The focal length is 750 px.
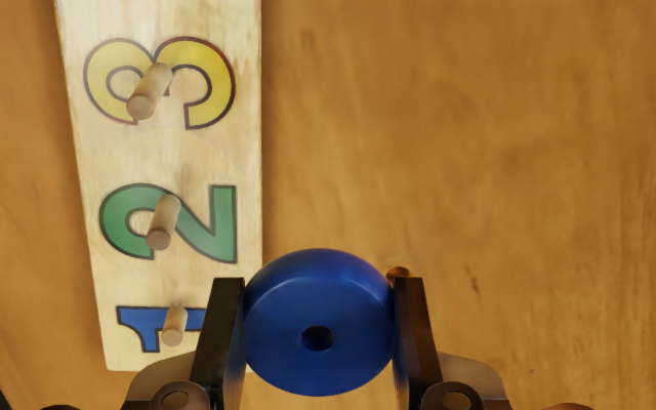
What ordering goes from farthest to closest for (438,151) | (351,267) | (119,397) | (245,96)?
1. (119,397)
2. (438,151)
3. (245,96)
4. (351,267)

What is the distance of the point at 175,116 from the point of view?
0.694ft

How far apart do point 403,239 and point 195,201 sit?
7.0cm

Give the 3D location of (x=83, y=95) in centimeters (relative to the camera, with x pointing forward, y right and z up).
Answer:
(20.8, -6.8, 3.0)

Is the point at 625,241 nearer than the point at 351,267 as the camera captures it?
No

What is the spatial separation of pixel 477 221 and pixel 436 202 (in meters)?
0.02

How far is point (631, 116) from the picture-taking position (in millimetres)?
227

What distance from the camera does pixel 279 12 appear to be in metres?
0.21

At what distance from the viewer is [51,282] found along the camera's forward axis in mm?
253

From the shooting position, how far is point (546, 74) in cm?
22.0

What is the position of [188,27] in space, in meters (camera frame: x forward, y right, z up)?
(0.199, -0.037, 0.047)

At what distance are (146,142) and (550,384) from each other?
0.566 feet

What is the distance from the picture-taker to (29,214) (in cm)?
24.0

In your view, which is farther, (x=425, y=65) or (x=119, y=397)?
(x=119, y=397)

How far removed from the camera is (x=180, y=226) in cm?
22.9

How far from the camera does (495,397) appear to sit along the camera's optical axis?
0.14m

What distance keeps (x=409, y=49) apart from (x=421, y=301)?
85mm
